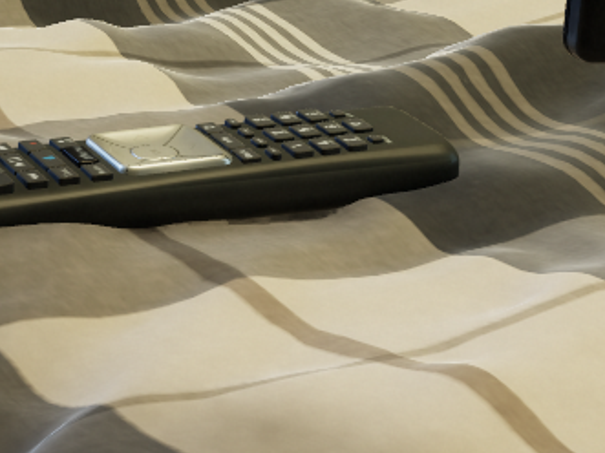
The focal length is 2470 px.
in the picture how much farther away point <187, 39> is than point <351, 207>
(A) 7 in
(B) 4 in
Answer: A
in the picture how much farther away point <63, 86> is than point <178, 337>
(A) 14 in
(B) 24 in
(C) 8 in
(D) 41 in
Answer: C
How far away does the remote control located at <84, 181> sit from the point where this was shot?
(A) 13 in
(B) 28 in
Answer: B
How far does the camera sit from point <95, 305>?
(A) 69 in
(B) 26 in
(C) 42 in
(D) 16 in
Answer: B
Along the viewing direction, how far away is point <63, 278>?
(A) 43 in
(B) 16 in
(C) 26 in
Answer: C
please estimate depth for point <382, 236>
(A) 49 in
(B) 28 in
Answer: B
